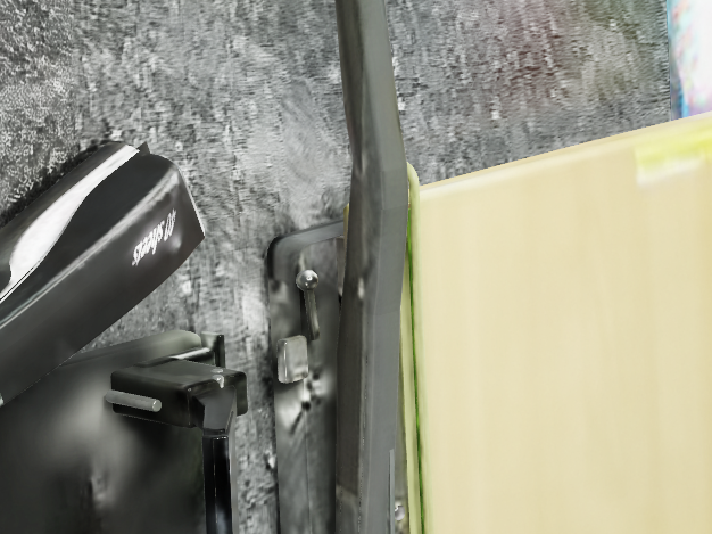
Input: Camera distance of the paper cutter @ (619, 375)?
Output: 2.42 meters
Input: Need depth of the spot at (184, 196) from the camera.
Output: 2.17 meters
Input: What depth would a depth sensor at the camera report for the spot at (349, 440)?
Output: 2.29 meters
